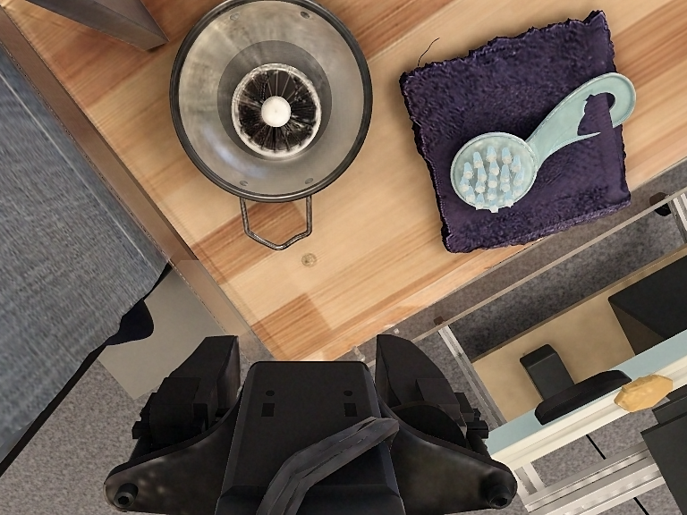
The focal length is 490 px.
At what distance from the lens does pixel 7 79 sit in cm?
24.5

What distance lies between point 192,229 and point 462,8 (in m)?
0.186

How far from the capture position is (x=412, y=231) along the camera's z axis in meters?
0.290

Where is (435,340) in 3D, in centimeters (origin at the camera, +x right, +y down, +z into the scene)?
(18.0, 16.4, 99.2)

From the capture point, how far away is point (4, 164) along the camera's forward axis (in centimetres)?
20.5

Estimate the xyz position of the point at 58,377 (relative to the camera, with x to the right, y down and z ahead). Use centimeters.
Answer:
(-10.2, 4.3, 16.9)

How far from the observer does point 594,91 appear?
0.258 m

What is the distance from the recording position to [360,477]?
80mm

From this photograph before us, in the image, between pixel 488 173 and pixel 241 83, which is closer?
pixel 241 83

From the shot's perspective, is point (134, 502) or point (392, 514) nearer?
point (392, 514)

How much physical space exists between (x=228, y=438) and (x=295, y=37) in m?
0.201

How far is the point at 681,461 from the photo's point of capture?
340 millimetres

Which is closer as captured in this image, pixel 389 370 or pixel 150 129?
pixel 389 370

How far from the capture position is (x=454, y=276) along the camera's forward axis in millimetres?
300

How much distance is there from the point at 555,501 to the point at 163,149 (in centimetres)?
35.3

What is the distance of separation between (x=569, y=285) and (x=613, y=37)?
2.574ft

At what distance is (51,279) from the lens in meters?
0.193

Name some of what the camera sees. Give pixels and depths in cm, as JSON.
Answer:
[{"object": "pale teal brush", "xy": [493, 166], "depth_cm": 24.6}]
